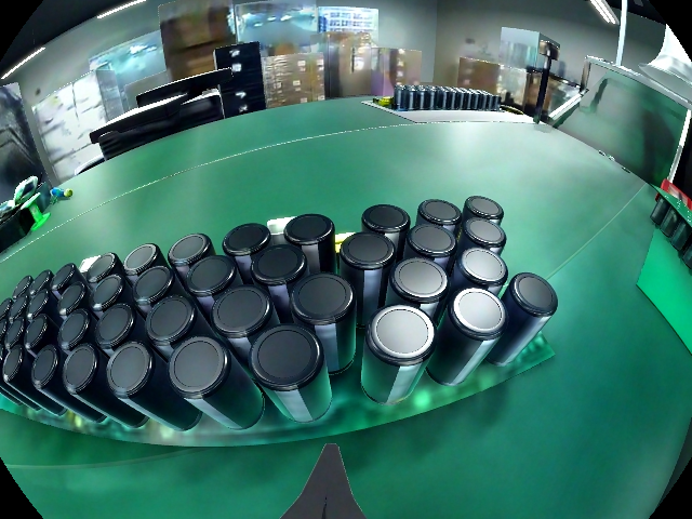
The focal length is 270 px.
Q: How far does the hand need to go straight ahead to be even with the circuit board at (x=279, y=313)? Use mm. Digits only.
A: 81
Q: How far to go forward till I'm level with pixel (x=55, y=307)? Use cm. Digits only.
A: 5
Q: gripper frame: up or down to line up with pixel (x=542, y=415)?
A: down
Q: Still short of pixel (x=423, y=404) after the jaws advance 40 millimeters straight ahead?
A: Yes
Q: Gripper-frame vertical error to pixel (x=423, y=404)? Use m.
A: down by 0.03
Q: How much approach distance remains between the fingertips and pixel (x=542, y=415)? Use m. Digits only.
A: 0.03
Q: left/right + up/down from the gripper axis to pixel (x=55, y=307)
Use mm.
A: left by 246 / up by 23
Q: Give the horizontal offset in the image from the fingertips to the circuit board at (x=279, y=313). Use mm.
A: left by 35
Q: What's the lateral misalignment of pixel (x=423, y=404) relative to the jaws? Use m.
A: right by 0.05
